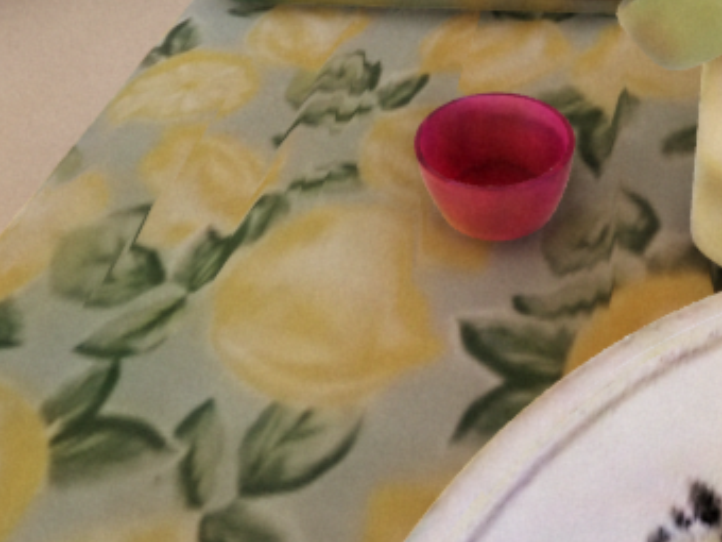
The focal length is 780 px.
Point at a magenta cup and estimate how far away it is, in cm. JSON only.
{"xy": [474, 160], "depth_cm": 32.7}
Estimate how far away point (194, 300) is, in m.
0.30
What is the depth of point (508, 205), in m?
0.28
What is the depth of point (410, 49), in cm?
41.0
